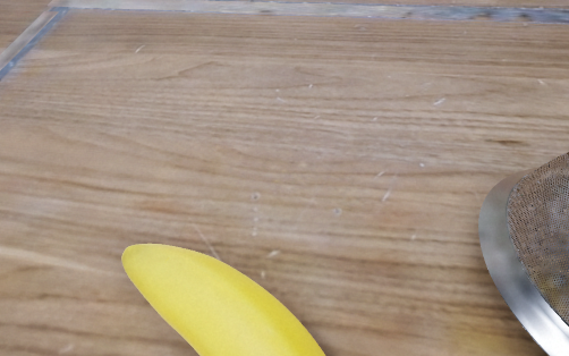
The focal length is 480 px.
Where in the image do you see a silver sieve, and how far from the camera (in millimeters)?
[525, 311], 169 millimeters

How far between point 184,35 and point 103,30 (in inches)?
2.82

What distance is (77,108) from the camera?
328 millimetres

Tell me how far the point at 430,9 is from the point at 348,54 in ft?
0.28

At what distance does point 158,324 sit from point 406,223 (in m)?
0.13

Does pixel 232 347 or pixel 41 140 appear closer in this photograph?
pixel 232 347

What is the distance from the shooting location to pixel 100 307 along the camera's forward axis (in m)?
0.23

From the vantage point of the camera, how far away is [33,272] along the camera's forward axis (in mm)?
245

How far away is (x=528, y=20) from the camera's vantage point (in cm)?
34.2

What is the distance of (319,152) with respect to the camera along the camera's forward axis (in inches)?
10.95

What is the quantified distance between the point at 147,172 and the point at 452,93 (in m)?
0.19

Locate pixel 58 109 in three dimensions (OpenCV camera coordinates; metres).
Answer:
(-0.154, -0.047, 0.330)

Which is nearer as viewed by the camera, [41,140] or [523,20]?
[41,140]

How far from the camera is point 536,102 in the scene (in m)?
0.29

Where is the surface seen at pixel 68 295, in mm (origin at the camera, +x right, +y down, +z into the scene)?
(-103, 56, 234)

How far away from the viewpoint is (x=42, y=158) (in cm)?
29.9

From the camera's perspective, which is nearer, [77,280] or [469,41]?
[77,280]

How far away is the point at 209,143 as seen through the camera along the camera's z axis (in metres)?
0.29

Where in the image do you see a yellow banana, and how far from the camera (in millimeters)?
(239, 316), 178 millimeters
